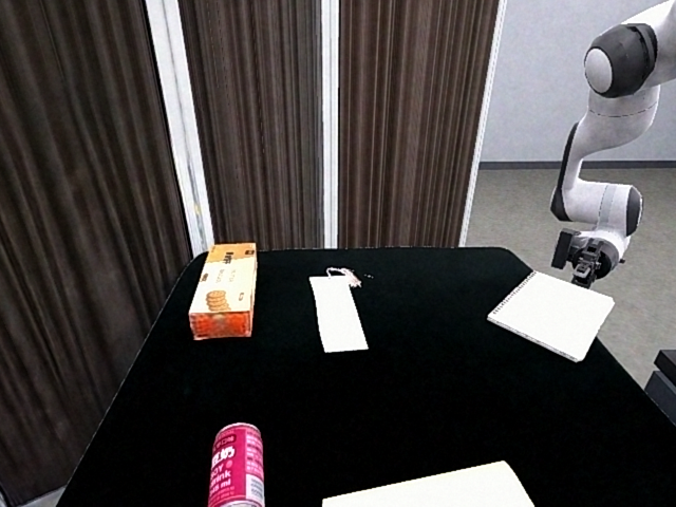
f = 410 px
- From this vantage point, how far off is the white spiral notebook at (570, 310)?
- 69.2 cm.
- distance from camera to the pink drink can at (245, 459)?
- 40.7 cm.
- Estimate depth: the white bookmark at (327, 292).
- 75.4 cm.
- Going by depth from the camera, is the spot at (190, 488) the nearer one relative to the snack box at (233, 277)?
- Yes.
